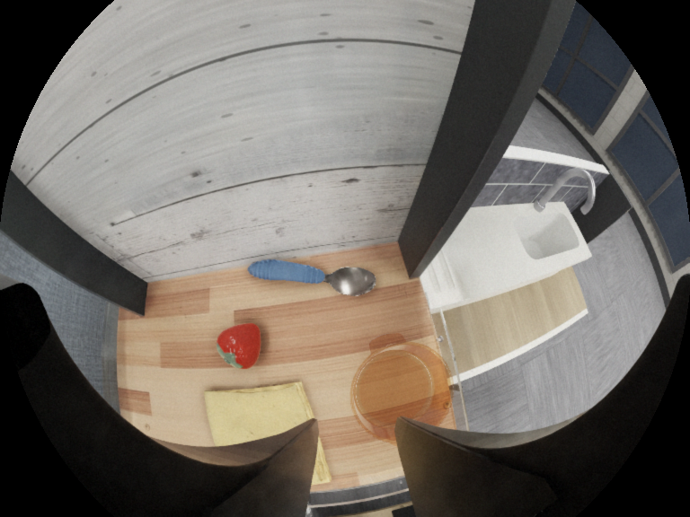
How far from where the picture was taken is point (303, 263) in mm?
256

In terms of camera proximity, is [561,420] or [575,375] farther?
[575,375]

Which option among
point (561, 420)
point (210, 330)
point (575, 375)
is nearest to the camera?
point (210, 330)

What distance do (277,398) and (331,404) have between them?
0.164ft

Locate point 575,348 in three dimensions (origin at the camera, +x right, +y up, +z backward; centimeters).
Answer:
(113.9, -44.6, -72.5)

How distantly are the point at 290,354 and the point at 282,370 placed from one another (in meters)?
0.02

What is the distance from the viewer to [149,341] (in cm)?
20.7

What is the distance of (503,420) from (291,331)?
958 millimetres

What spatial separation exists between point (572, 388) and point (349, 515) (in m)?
1.11

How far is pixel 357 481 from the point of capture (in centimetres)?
15.7

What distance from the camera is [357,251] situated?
26.3 centimetres

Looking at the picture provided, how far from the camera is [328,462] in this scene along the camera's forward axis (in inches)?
6.55

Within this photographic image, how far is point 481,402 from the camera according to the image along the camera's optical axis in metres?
0.67

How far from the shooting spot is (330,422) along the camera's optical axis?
186 millimetres

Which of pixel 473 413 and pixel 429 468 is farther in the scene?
pixel 473 413

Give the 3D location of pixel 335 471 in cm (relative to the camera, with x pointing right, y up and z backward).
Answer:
(-0.9, -20.1, -16.2)

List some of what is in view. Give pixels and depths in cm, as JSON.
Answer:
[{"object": "spoon", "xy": [291, 270], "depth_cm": 23.3}, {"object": "clear orange pot", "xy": [394, 385], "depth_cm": 20.0}, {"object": "red strawberry", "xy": [240, 342], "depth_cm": 18.5}]

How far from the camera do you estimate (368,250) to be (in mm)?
264
